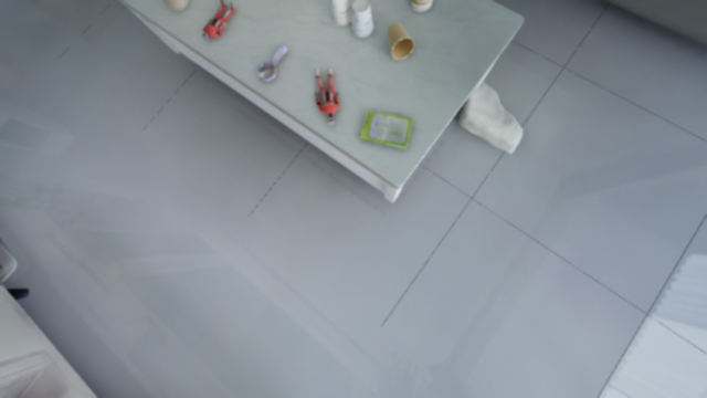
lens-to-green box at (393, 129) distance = 0.735 meters
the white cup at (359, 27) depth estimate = 0.789 meters
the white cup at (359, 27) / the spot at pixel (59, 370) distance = 1.808 meters
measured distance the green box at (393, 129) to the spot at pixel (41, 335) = 1.754 meters
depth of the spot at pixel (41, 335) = 1.105 meters
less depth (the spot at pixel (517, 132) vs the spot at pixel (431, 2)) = The spot at pixel (431, 2)
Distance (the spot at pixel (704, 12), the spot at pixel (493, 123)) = 0.923 meters
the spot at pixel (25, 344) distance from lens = 1.021 meters
